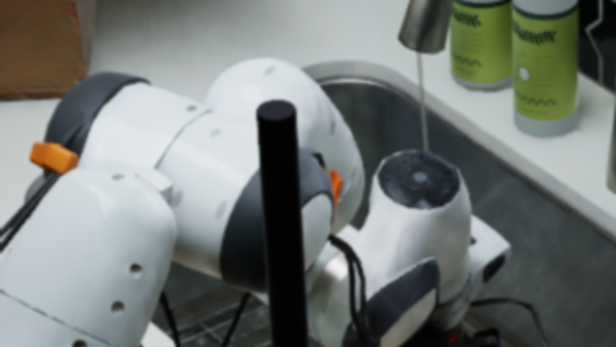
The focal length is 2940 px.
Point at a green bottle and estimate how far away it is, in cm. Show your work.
Location: (557, 25)
Opposite edges: (512, 52), (578, 52)
Span in the image = 578 - 512 = 66 px
Actual span ≈ 6.2 cm
Depth = focal length * actual span / span in the image = 2940 * 6.2 / 66 = 276.2 cm
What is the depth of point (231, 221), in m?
2.026
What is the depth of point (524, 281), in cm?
282.0
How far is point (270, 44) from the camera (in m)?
2.940
